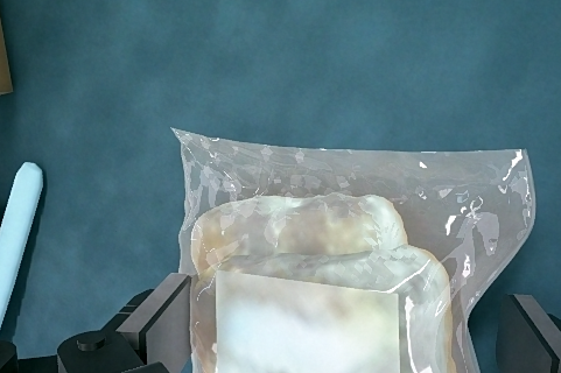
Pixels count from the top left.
Q: Is the toothbrush @ (27, 178) at a distance of less than 9 cm from the tips of the gripper fingers? Write 1 for yes and 0 for no.
A: 0
